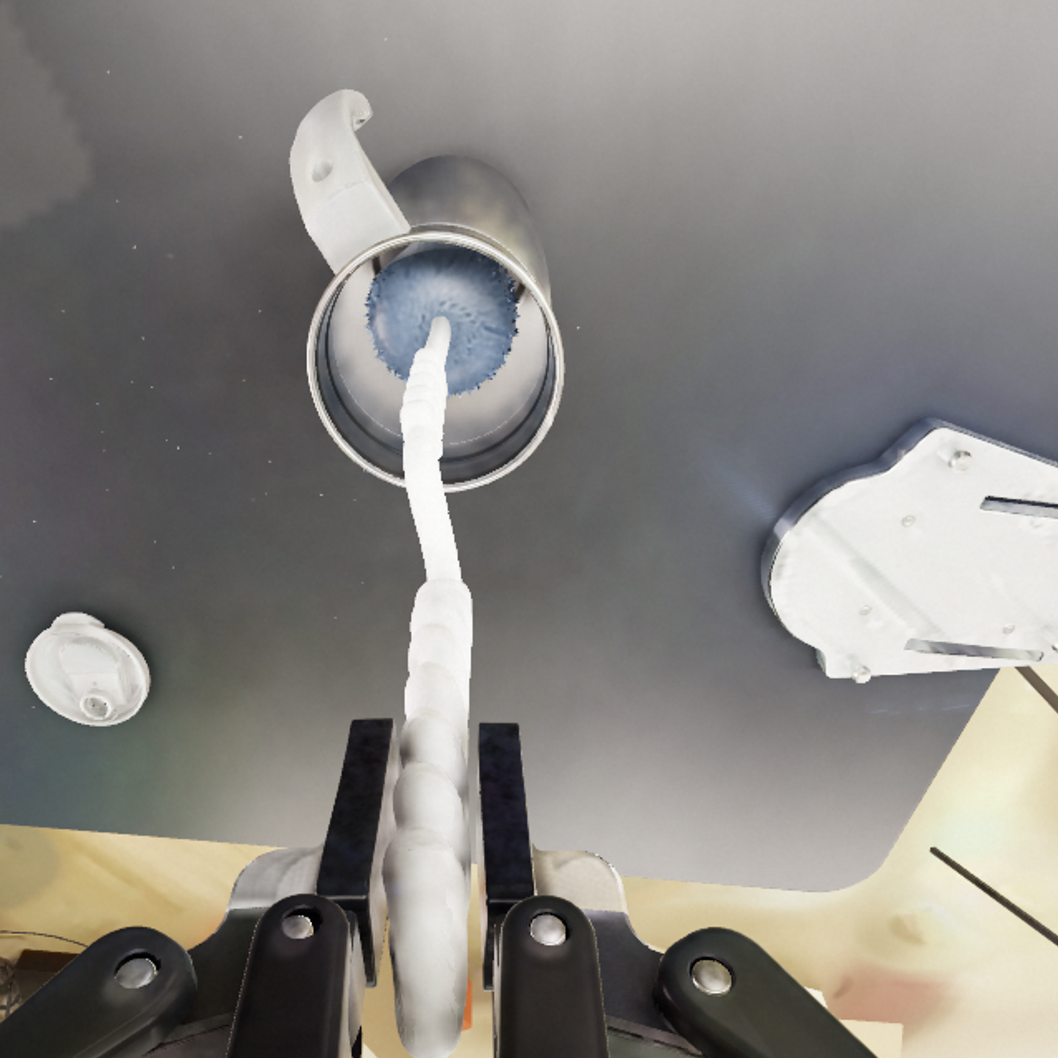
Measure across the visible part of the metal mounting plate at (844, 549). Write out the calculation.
Real size ≈ 16.5 cm
Edge pixels: (945, 671), (1022, 449)
Apparent size = sqrt((1022 - 945)^2 + (671 - 449)^2) = 235 px
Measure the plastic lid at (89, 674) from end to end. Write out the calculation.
Real size ≈ 8.6 cm
Edge pixels: (36, 639), (140, 707)
Apparent size = sqrt((140 - 36)^2 + (707 - 639)^2) = 124 px
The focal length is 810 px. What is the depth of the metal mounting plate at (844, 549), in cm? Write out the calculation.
Distance from the camera = focal length * real size / apparent size = 810 * 16.5 / 235 = 56.9 cm
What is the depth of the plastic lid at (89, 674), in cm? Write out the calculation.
Distance from the camera = focal length * real size / apparent size = 810 * 8.6 / 124 = 56.2 cm
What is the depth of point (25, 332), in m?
0.477
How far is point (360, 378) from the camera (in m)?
0.336
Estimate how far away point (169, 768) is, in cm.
67.2
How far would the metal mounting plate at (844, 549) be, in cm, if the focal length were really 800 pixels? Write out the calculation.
Distance from the camera = focal length * real size / apparent size = 800 * 16.5 / 235 = 56.2 cm
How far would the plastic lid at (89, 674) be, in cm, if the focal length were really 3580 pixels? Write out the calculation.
Distance from the camera = focal length * real size / apparent size = 3580 * 8.6 / 124 = 248.3 cm
